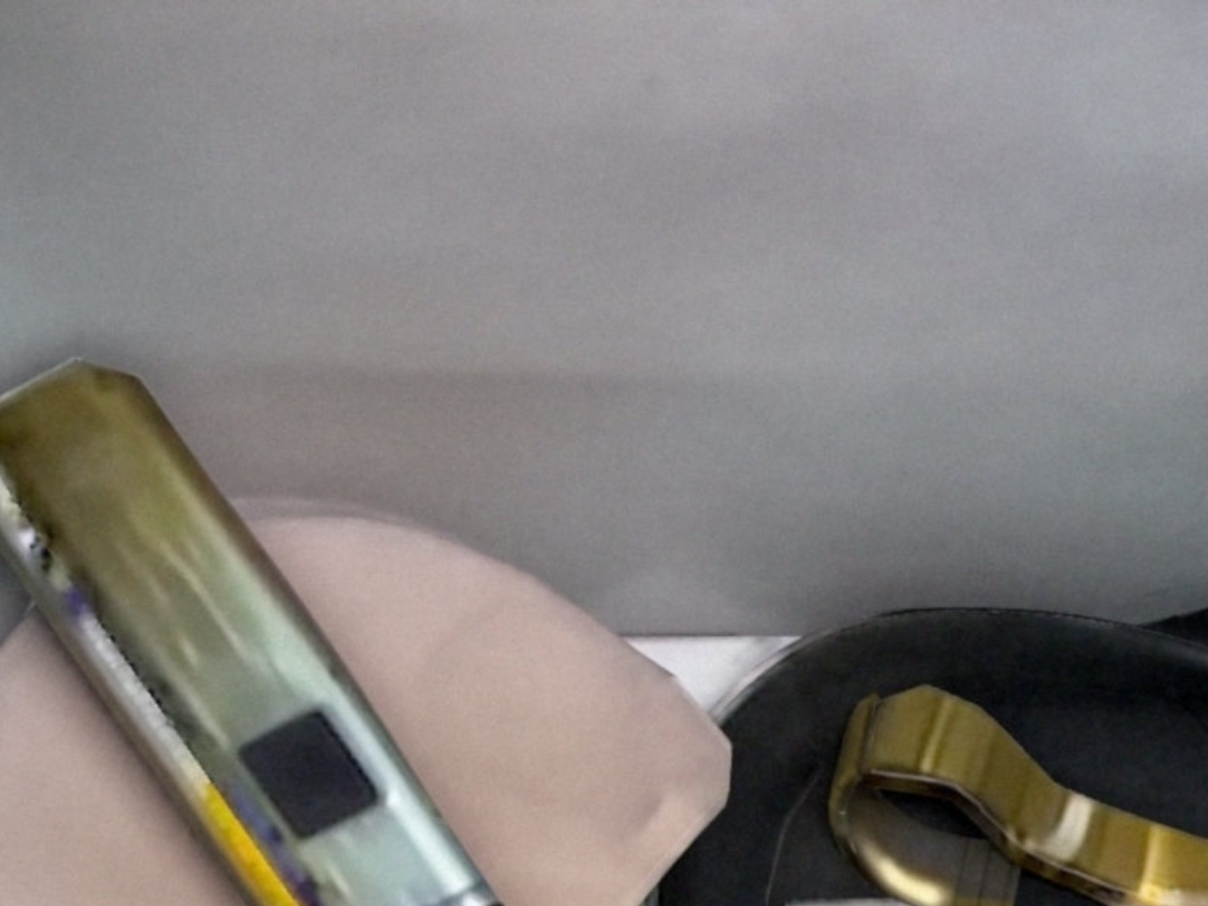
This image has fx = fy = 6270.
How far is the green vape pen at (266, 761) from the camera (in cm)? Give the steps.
True size ~ 2.7 cm
Endpoints: (186, 818), (365, 693)
Size in the image = sqrt((365 - 186)**2 + (818 - 693)**2) = 218 px
Distance = focal length * true size / size in the image = 6270 * 2.7 / 218 = 77.7 cm
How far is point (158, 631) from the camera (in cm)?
77.7
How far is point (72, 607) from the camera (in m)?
0.780
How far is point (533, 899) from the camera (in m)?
0.780
